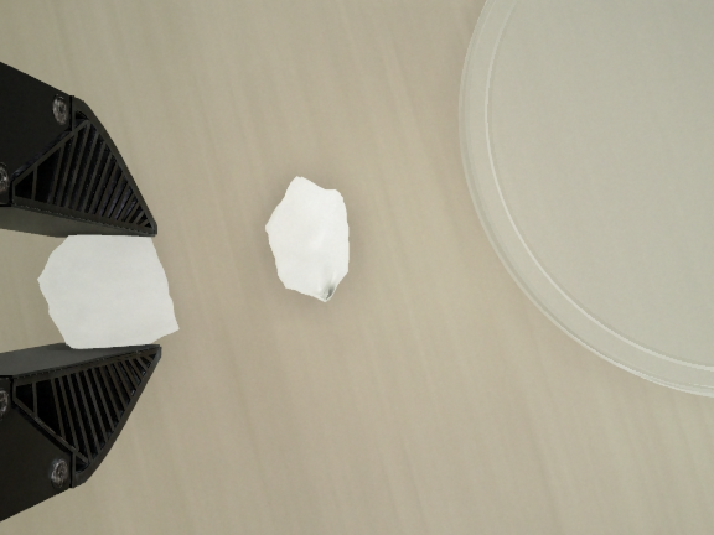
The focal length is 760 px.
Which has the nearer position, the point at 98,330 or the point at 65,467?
the point at 65,467

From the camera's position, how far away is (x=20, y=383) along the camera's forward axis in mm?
136

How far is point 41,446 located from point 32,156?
0.053 meters

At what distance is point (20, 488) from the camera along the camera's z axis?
0.136 metres

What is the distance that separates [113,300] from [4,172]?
0.193 feet

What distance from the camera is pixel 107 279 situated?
0.618 ft

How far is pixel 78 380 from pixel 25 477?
0.077ft

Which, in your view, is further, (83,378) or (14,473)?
(83,378)

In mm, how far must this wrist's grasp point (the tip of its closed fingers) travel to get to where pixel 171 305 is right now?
18

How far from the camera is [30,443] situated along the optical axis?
0.456 feet

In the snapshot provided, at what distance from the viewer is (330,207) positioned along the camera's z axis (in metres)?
0.209

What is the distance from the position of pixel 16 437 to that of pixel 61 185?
0.048 metres

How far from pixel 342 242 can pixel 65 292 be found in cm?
7.2

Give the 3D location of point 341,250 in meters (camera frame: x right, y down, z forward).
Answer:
(-0.004, -0.005, 0.211)

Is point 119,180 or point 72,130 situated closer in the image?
point 72,130

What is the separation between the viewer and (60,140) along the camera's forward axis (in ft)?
0.495

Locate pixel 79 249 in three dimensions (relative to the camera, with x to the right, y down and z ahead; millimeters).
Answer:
(-67, -4, 189)

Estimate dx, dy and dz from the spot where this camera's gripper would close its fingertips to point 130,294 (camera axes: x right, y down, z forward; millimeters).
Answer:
(9, 1, -11)

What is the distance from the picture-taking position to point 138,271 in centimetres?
19.0

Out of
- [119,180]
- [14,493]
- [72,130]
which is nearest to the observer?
[14,493]

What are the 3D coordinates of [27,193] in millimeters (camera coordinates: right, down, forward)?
(-59, -13, 141)

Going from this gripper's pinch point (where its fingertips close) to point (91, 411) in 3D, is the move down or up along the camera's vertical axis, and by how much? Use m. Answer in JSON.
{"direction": "down", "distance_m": 0.024}

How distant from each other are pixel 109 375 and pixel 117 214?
0.036 m

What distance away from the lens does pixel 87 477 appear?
0.521ft

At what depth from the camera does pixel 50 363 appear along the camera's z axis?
15.4 cm

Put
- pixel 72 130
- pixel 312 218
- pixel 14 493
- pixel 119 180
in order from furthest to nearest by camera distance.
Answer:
pixel 312 218, pixel 119 180, pixel 72 130, pixel 14 493
